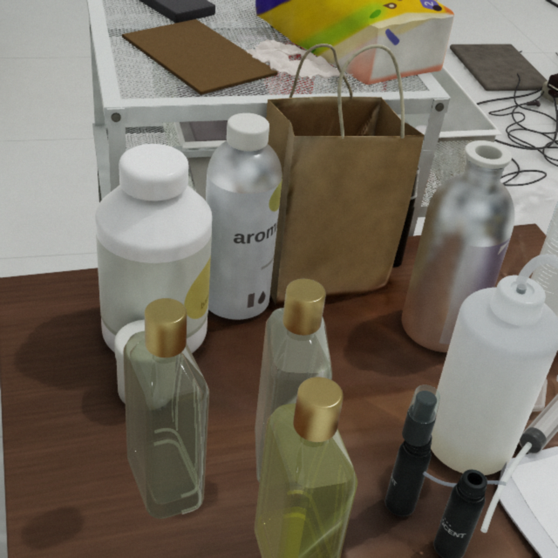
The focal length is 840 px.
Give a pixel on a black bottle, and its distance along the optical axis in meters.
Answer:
(411, 479), 0.605 meters

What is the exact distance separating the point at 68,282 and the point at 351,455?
1.070 ft

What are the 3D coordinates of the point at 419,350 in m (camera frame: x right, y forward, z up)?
(0.131, 0.781, -0.066)

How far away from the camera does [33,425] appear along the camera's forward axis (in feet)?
2.20

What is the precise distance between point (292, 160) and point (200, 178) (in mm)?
155

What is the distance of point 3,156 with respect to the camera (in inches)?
67.56

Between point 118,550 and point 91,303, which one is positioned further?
point 91,303

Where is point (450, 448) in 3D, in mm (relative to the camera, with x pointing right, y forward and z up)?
(134, 658, -133)

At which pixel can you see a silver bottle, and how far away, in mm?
[454,242], 702 mm

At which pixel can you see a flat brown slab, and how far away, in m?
[191,57], 0.833 m

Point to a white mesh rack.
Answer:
(134, 112)

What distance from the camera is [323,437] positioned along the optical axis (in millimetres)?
496

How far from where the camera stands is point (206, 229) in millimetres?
677

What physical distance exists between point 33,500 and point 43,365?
5.52 inches

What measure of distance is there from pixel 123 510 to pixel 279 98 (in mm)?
385

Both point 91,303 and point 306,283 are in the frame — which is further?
point 91,303

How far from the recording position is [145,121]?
2.510ft

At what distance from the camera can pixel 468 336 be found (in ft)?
1.96

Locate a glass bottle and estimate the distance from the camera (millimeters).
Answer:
(159, 409), 537 millimeters

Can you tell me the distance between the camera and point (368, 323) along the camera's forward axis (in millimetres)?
804

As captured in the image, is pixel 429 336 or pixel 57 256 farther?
pixel 57 256

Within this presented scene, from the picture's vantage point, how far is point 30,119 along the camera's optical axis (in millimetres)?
1841
